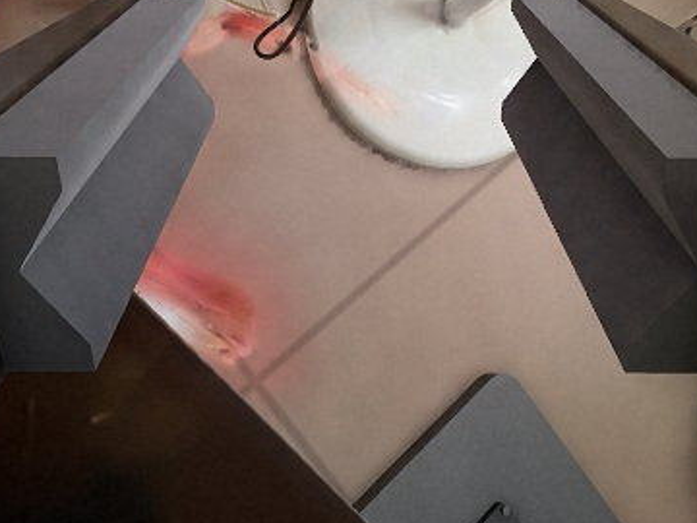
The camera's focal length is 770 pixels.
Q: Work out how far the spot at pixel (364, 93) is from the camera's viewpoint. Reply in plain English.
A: From where the picture was taken, the spot at pixel (364, 93) is about 931 mm away.
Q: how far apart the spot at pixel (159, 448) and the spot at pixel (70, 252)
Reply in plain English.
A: The segment joining the spot at pixel (159, 448) and the spot at pixel (70, 252) has a length of 389 mm.
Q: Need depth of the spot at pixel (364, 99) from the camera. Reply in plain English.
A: Judging by eye, the spot at pixel (364, 99) is 931 mm from the camera.
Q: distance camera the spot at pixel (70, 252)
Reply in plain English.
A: The spot at pixel (70, 252) is at a depth of 67 mm.
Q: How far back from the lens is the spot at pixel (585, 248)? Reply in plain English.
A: In this image, the depth of the spot at pixel (585, 248) is roughly 76 mm.
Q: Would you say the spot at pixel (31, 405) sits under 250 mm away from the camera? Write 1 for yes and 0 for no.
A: 0
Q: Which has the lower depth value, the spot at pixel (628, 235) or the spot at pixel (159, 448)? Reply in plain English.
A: In this photo, of the spot at pixel (628, 235) and the spot at pixel (159, 448), the one closer to the camera is the spot at pixel (628, 235).
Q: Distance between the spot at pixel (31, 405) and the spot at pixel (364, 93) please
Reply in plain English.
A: The spot at pixel (31, 405) and the spot at pixel (364, 93) are 619 mm apart.
